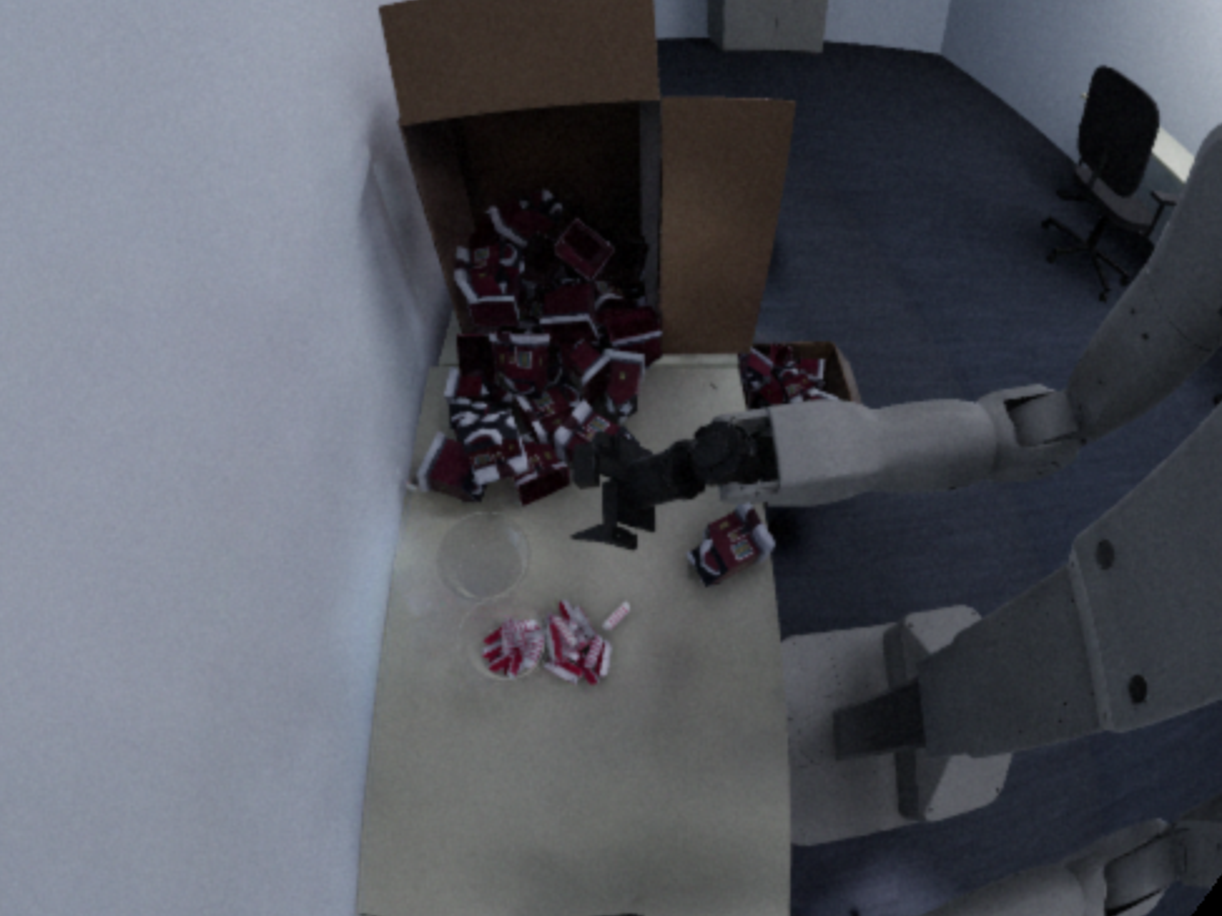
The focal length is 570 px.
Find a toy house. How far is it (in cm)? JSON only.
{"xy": [570, 299], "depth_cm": 99.1}
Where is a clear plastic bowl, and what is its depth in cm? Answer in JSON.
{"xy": [465, 568], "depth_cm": 87.8}
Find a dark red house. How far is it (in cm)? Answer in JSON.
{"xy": [741, 548], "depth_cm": 78.7}
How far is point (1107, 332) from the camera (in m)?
0.376
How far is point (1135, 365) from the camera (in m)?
0.338
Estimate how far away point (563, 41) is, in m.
0.628
